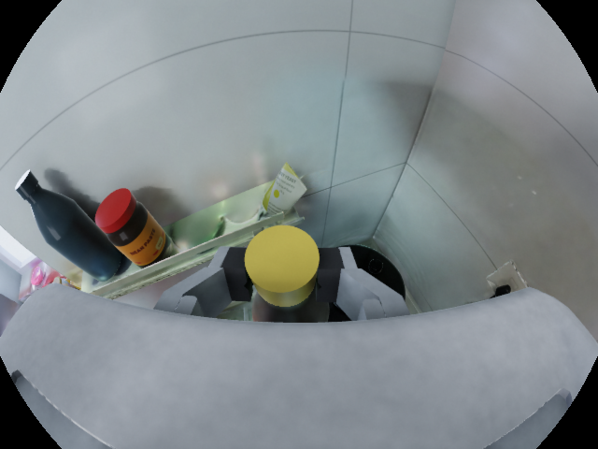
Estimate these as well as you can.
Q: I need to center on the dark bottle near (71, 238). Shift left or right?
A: My answer: left.
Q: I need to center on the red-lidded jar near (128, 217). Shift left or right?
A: My answer: left.
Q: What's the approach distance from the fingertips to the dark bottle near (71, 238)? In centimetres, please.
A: It's 6.6cm.
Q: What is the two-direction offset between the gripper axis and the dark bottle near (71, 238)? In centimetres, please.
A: Move the gripper 27.5cm to the left and 3.7cm down.
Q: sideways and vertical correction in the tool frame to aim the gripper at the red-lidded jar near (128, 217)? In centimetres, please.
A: Aligning the claw with the red-lidded jar near (128, 217) in the end effector's frame takes 17.9cm to the left and 2.3cm down.
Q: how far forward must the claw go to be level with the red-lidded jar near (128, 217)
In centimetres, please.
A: About 9.6cm along the axis.
